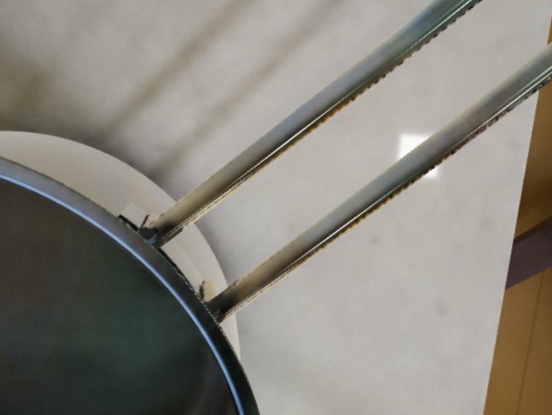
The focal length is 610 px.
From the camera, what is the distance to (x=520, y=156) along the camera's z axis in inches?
9.38

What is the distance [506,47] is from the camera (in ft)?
0.755

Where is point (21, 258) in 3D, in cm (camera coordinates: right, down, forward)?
(-9.6, 1.9, 22.4)

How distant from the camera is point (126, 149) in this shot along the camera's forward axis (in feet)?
0.741

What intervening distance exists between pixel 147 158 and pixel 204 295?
0.091 meters

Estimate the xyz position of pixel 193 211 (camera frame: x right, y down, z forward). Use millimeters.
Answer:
(-18, 1, 135)

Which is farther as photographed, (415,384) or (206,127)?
(415,384)

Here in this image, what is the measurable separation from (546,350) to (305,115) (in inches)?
51.39

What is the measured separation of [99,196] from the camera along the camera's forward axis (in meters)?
0.149

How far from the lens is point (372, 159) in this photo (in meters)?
0.234

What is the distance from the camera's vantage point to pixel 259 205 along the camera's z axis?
0.767 ft

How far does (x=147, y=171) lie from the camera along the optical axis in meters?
0.228

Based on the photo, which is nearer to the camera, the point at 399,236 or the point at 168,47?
the point at 168,47

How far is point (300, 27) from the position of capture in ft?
0.731

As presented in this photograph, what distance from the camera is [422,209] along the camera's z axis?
0.239m

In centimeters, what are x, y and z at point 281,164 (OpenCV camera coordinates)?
(0.2, -1.6, 23.1)

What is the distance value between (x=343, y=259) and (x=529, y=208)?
1073mm

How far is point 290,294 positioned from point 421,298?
0.172 feet

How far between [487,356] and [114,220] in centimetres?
18.6

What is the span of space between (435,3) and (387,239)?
13.1cm
